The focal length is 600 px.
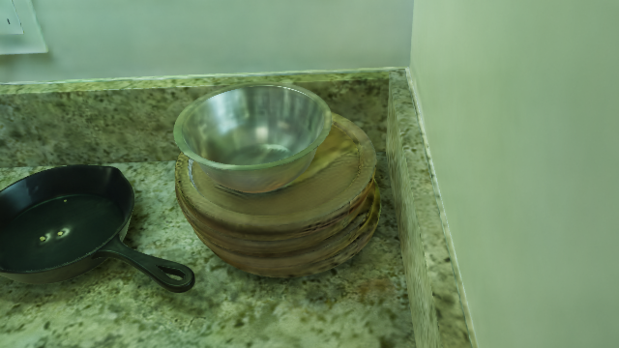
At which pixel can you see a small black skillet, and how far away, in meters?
[67, 221], 0.621 meters

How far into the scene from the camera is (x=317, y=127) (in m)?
0.54

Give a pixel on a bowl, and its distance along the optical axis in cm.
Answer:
(293, 123), 57.5 cm

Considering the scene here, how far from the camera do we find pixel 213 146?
56.6 cm

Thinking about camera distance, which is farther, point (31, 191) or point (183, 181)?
point (31, 191)

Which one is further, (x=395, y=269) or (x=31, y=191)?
(x=31, y=191)

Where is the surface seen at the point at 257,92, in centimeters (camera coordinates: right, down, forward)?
(-5.0, -7.9, 57.6)

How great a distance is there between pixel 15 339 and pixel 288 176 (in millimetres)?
274

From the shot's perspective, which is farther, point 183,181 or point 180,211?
point 180,211

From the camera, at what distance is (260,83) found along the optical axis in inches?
22.65

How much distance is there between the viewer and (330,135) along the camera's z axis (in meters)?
0.60

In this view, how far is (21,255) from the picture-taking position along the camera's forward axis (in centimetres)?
58.5

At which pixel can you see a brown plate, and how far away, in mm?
[349,230], 542 mm

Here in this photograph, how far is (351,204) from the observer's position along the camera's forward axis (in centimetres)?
51.6

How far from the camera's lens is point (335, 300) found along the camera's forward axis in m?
0.53

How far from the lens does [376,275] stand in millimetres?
550

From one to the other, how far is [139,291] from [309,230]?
0.568ft

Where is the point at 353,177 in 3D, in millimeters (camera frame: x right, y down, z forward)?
(40, 3, 546)

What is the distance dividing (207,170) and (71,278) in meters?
0.18

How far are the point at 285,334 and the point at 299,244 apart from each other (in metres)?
0.08
